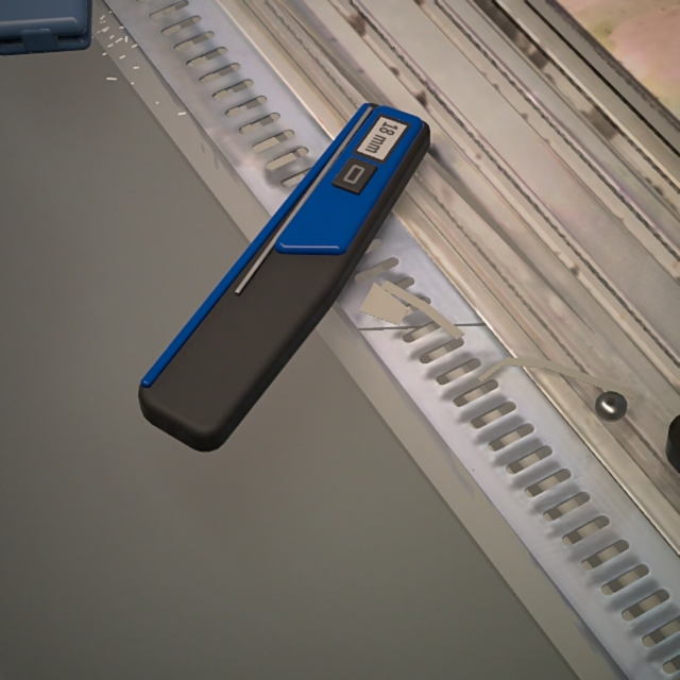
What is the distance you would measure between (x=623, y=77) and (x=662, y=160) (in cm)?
3.8

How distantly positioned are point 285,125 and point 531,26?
0.13 m

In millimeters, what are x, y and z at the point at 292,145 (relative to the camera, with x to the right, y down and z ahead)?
(-19, -77, 752)

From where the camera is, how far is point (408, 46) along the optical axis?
2.576 feet

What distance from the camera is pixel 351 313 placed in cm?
69.9

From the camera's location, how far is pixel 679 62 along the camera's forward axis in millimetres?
774

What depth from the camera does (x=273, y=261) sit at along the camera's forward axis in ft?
2.29

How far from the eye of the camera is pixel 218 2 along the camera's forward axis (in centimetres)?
80.3

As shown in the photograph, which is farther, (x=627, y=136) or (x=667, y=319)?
(x=627, y=136)

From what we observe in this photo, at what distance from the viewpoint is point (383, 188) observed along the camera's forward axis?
2.348 feet

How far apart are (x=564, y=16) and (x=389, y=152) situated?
0.12 m

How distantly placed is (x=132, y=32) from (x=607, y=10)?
0.647ft

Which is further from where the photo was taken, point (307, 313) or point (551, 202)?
point (551, 202)

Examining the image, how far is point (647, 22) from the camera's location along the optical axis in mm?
789

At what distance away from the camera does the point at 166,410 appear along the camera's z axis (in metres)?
0.66

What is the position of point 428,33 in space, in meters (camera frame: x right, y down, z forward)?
(0.037, -0.126, 0.789)

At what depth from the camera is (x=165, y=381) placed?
66.5 centimetres

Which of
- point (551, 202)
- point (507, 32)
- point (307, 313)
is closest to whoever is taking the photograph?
point (307, 313)

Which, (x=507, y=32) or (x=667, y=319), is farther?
(x=507, y=32)

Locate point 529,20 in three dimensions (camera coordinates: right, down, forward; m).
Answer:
(0.081, -0.136, 0.818)

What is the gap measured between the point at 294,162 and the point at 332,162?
26 mm

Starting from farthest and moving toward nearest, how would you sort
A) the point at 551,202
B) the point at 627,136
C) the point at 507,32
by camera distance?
the point at 507,32 → the point at 627,136 → the point at 551,202

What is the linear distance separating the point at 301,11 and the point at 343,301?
0.519ft
